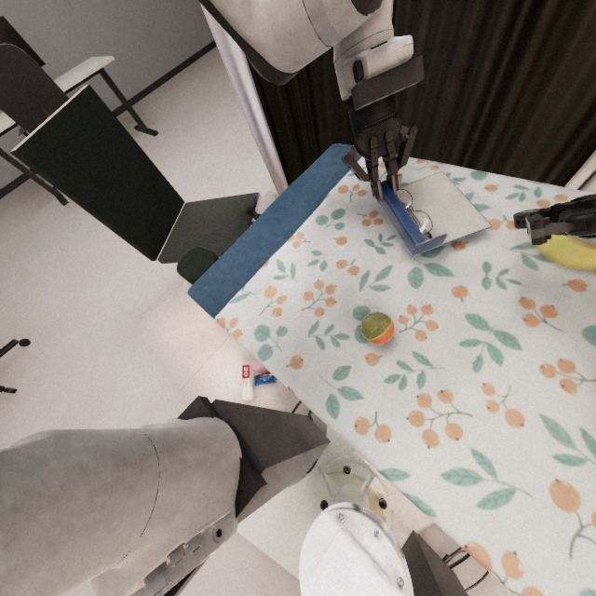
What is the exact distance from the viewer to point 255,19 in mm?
283

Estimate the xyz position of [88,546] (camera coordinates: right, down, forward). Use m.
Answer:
(-0.145, 0.171, 0.161)

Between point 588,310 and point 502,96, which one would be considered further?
point 502,96

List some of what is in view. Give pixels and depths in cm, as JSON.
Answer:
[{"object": "office chair", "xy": [90, 145], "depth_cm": 84.3}, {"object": "spectacle case", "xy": [449, 227], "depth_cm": 42.0}]

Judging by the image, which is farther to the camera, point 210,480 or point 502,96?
point 502,96

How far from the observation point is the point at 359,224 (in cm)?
51.2

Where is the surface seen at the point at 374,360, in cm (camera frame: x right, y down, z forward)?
(12.3, 10.1, 37.4)

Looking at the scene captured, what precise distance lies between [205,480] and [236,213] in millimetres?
1061

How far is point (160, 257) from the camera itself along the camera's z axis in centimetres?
110.5

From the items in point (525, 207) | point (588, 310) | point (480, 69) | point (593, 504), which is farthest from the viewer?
point (480, 69)

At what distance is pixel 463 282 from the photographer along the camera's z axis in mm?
396

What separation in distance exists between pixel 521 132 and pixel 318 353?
719 mm

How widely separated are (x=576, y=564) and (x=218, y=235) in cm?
119.8

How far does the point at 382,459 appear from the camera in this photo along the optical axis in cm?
31.3

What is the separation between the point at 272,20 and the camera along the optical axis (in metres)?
0.281

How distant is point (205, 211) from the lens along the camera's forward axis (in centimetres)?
118.8

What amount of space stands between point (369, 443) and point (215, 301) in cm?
39.2

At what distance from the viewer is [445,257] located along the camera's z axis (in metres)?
0.426
